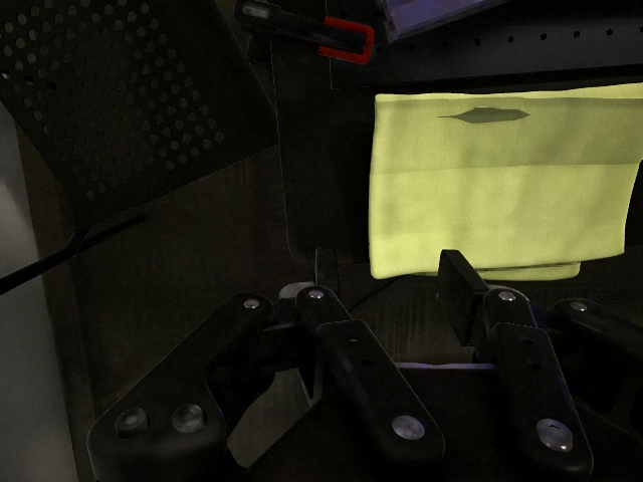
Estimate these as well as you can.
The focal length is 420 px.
How far is the yellow folded cloth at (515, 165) from where the fingertips are? Answer in a sentence. The gap between the jaw tips and the yellow folded cloth is about 21.3 cm.
What's the approach distance from the fingertips to point (578, 177)? Answer in a sentence. Only counting the approach direction, point (578, 177) is forward of the fingertip plane by 16.9 cm.
Could you work out how far sideways the hand needs to shift to line up with point (599, 10)? Answer in a sentence. The lateral offset of point (599, 10) from the gripper fingertips is 18.3 cm right.
How far are the fingers' ends from point (439, 68)? Answer in a sentence. Point (439, 68) sits 21.8 cm from the gripper's fingertips.
